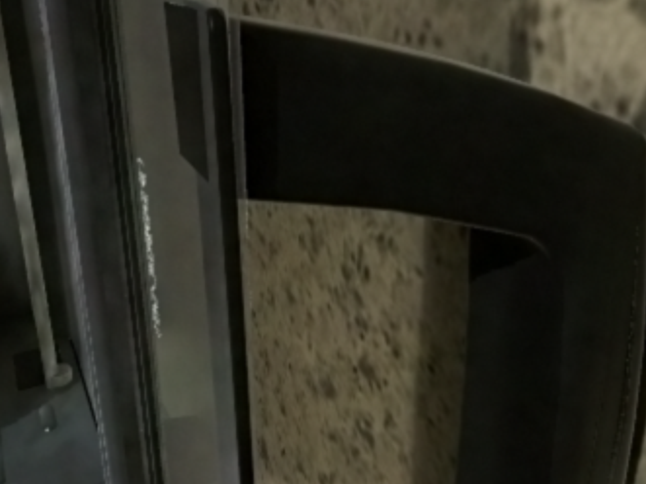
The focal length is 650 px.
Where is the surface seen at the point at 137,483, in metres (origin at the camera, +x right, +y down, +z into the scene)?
(-0.080, 0.103, 0.287)

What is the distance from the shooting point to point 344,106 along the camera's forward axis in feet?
0.196

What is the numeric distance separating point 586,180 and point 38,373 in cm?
35.9

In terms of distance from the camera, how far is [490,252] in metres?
0.084

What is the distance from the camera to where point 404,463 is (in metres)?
0.152

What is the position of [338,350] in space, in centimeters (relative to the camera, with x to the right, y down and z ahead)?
(0.4, 2.8, 17.2)

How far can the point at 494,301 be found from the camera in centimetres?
8.5

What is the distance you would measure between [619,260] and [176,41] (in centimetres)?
5.4

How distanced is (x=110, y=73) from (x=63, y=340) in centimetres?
25.0

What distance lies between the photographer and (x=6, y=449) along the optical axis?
0.314 m

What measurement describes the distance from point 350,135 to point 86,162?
17.9cm

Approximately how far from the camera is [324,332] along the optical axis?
17.7 cm

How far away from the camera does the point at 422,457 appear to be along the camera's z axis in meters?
0.145

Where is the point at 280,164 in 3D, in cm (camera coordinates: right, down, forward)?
(-0.4, -0.7, 6.0)

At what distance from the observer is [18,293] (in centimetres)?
41.4

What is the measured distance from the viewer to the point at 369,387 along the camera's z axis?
16.0 centimetres
